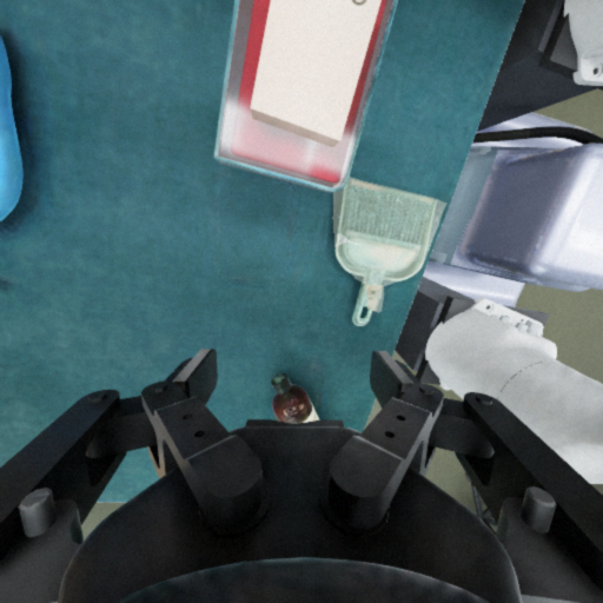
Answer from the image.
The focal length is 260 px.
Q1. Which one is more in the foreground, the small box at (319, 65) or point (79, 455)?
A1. Point (79, 455)

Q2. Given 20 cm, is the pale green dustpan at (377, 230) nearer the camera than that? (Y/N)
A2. N

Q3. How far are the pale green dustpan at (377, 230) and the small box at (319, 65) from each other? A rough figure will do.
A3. Approximately 25 cm

